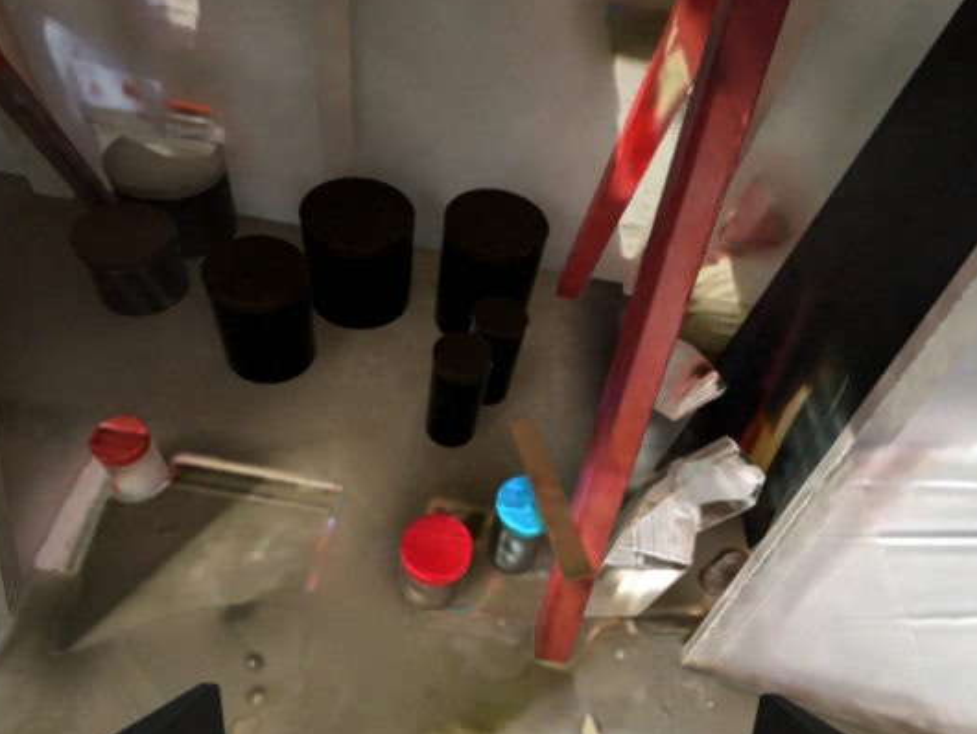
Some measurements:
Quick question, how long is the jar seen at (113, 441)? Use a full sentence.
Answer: From one end to the other, the jar seen at (113, 441) is roughly 12.4 centimetres.
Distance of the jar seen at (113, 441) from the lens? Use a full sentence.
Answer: The jar seen at (113, 441) has a depth from the camera of 84.8 centimetres.
